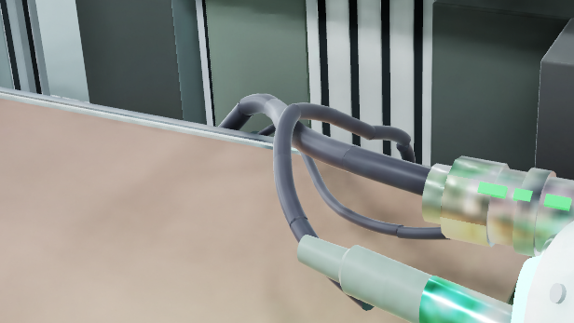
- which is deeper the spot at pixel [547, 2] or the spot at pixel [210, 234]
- the spot at pixel [547, 2]
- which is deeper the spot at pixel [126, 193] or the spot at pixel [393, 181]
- the spot at pixel [126, 193]
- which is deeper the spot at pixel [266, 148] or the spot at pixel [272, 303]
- the spot at pixel [266, 148]
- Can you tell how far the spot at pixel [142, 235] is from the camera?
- approximately 44.1cm
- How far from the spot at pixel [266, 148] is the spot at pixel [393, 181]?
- approximately 18.0cm
